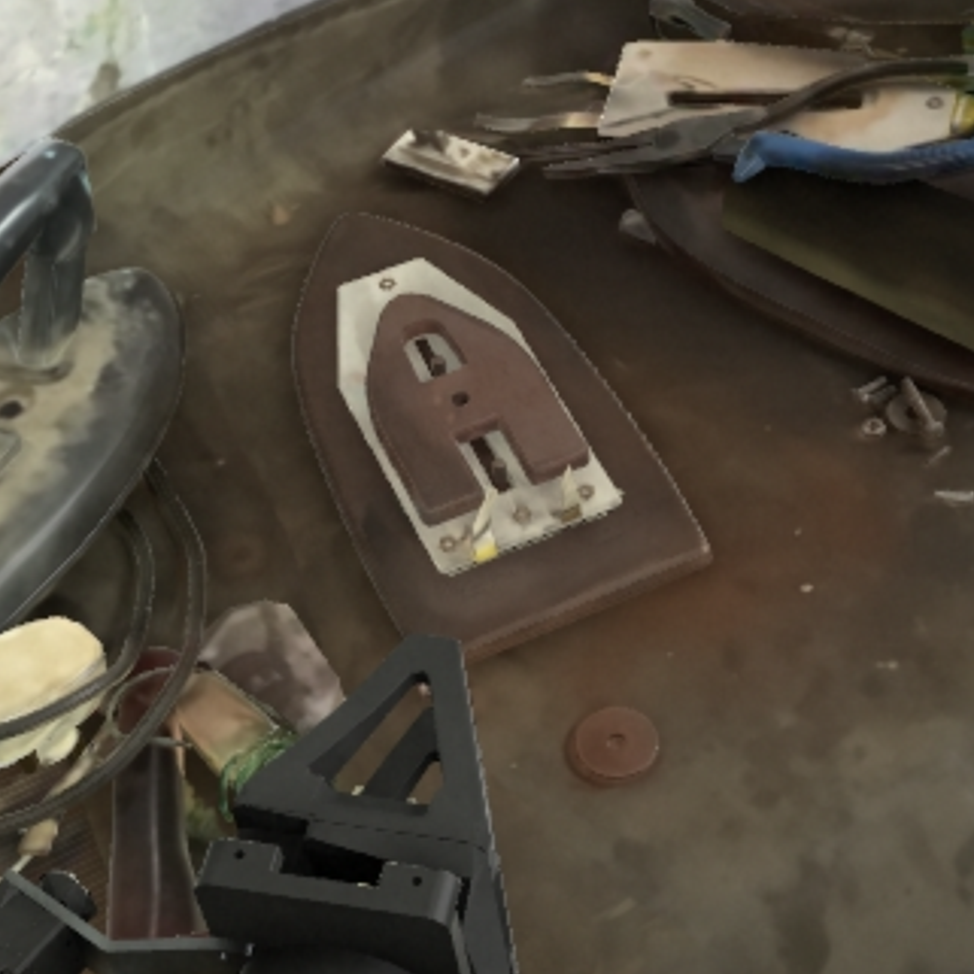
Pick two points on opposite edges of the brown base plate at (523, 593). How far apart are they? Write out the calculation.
Actual size ~ 12.1 cm
Edges: (331, 486), (588, 358)
Apparent size = sqrt((588 - 331)**2 + (486 - 358)**2) = 287 px
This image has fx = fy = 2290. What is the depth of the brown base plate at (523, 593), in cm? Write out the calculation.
Distance from the camera = focal length * actual size / apparent size = 2290 * 12.1 / 287 = 96.5 cm
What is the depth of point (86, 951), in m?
0.601
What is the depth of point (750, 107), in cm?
103.7
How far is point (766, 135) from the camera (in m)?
1.009
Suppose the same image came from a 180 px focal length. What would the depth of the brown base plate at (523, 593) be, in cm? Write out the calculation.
Distance from the camera = focal length * actual size / apparent size = 180 * 12.1 / 287 = 7.6 cm
